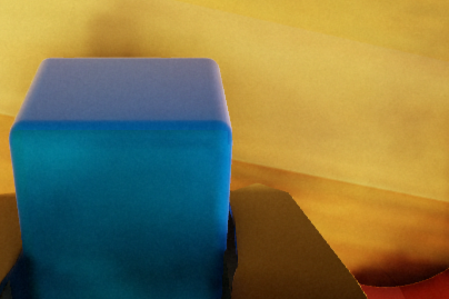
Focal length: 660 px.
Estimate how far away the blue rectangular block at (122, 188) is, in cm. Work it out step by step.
Actual size ≈ 2.8 cm
Opposite edges: (14, 188), (230, 188)
Apparent size = 230 - 14 = 216 px
Depth = focal length · actual size / apparent size = 660 · 2.8 / 216 = 8.6 cm
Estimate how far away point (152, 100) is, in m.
0.091
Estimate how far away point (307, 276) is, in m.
0.087
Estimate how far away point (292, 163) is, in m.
0.135
